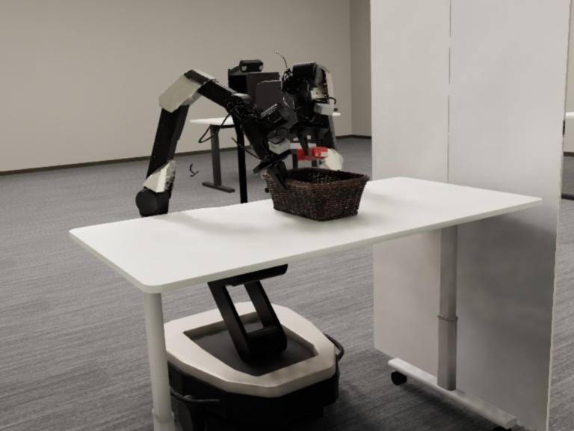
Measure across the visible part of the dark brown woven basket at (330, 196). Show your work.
Physical size ≈ 27.1 cm
Edge pixels: (267, 187), (360, 200)
Apparent size = √((360 - 267)² + (200 - 187)²) = 94 px
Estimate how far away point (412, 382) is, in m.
2.28
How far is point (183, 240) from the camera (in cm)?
145.4
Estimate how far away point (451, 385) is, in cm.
203.1
